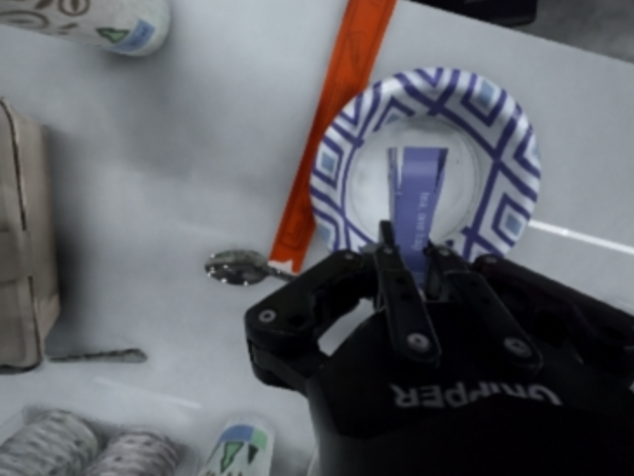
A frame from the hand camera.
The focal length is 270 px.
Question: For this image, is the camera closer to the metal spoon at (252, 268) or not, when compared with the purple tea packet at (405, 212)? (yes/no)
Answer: No

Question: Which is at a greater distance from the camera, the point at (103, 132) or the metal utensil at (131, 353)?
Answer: The metal utensil at (131, 353) is further away.

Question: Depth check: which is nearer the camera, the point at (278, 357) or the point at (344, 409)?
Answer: The point at (344, 409).

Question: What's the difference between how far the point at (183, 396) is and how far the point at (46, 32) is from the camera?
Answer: It's 17.4 cm deeper.

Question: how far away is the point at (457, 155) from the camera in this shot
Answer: Estimated at 19.4 cm.

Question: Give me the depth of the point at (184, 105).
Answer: 21.1 cm or so.

